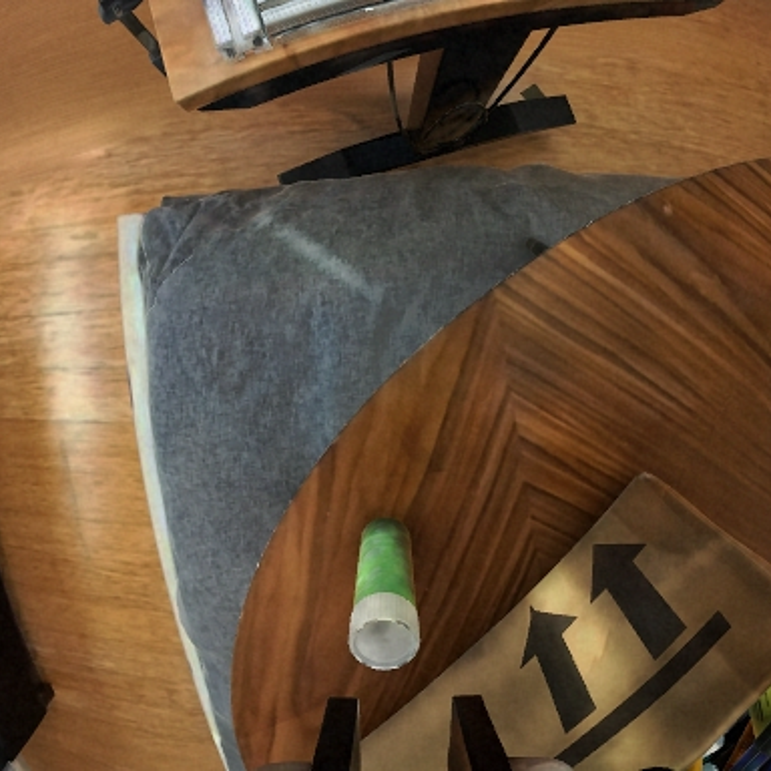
- Camera-to-green cylinder range? Roughly is fine.
- Approximately 15 cm.
- Determine whether the green cylinder is narrower than 0.7 cm. Reply YES or NO.
- NO.
